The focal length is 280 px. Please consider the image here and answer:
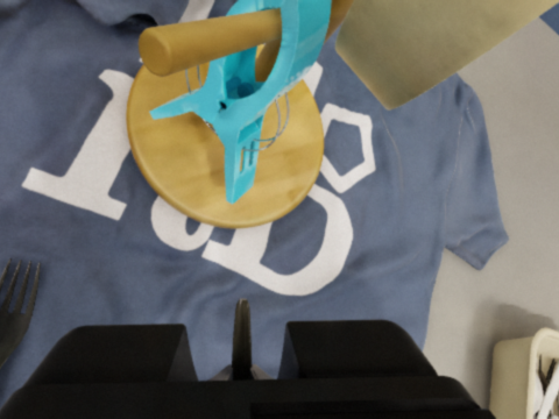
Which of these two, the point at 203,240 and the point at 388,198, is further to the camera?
the point at 388,198

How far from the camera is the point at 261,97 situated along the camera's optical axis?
0.381ft

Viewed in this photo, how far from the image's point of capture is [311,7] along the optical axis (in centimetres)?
9.4

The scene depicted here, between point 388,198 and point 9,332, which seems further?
point 388,198

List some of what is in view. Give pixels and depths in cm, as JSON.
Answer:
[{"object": "white plastic utensil", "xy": [556, 380], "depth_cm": 32.5}, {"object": "black plastic fork", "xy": [0, 327], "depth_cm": 15.1}, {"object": "light blue clamp", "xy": [302, 33], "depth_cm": 9.5}]

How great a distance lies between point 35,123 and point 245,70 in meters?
0.152

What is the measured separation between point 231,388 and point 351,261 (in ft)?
0.814

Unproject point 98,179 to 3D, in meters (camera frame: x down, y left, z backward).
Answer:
(-0.021, 0.128, -0.187)

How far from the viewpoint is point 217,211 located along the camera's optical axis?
0.208 meters

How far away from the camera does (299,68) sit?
10.8 cm

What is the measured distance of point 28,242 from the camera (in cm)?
16.4

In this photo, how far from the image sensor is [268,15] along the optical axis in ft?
0.286

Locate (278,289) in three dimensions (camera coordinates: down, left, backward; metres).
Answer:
(0.065, 0.002, -0.233)

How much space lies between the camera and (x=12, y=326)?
6.05 inches

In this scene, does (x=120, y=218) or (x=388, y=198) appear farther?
(x=388, y=198)

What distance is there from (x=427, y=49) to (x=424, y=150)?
304 mm

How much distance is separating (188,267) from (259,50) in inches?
7.44

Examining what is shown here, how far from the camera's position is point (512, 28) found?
4.7cm
